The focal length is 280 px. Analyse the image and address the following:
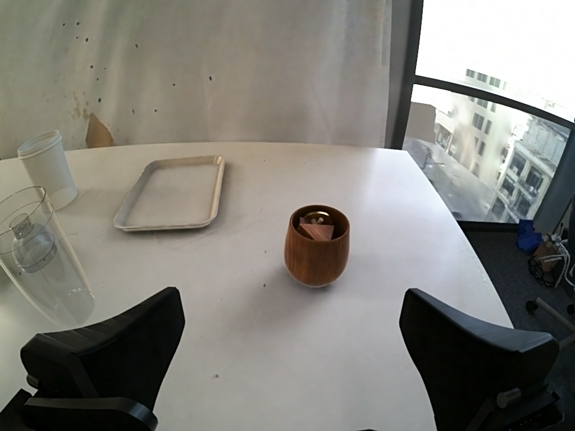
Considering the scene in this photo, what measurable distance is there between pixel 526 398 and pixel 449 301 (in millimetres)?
295

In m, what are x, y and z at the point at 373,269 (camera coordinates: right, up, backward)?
(0.112, -0.070, -0.352)

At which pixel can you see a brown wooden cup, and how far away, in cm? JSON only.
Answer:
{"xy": [310, 259], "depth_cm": 28.5}

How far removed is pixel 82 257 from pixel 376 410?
43.2 centimetres

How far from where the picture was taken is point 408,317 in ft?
0.359

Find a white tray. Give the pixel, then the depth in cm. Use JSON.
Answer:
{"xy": [170, 182], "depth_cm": 51.5}

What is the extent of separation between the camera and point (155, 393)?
0.271ft

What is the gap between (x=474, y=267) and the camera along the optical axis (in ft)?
1.141

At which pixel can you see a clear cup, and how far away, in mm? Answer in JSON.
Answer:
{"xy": [49, 273], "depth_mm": 200}

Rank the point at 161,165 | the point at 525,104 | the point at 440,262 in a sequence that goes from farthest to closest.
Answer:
the point at 525,104
the point at 161,165
the point at 440,262

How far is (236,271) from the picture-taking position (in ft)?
1.134

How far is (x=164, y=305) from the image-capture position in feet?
0.324

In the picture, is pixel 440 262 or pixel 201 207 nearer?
pixel 440 262

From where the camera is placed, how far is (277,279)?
33.7 cm

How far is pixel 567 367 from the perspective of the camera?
724 mm

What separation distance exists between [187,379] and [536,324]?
5.247ft

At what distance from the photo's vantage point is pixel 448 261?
360 millimetres

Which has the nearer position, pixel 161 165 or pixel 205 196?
pixel 205 196

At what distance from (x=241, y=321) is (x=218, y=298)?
4.2cm

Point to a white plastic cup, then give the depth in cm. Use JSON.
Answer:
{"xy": [44, 163], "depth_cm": 38.1}

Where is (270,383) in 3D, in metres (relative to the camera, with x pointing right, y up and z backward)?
(-0.015, -0.157, -0.231)
